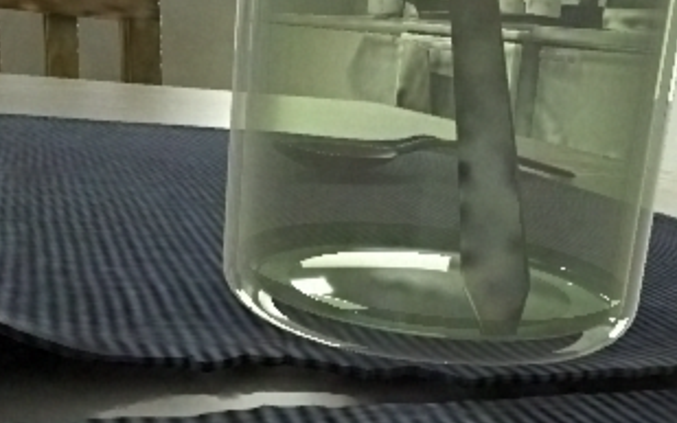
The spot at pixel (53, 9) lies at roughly 82.5 cm from the camera.
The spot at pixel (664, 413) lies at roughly 13.0 cm from the camera.
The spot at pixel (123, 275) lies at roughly 18.3 cm from the camera.
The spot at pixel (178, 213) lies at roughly 24.6 cm from the camera.
